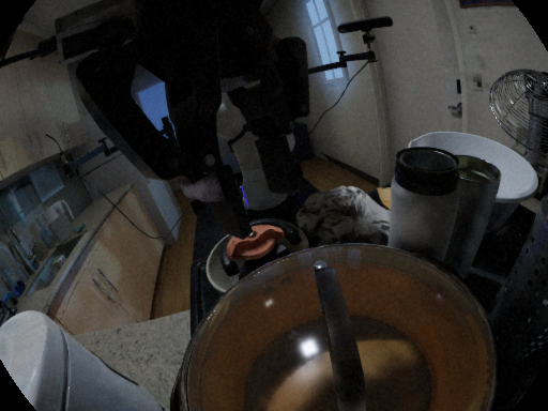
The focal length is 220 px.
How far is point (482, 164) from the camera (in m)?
0.177
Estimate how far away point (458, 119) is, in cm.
109.0
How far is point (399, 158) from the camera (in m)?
0.169
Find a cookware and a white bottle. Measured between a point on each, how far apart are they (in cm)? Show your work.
Cookware: at (255, 246), depth ~ 21.4 cm
White bottle: at (430, 198), depth ~ 14.2 cm
Gap in the image plane ~ 15.2 cm
Depth gap = 21.4 - 14.2 = 7.2 cm
Total distance = sqrt(gap in the image plane**2 + depth gap**2) = sqrt(15.2**2 + 7.2**2) = 16.8 cm
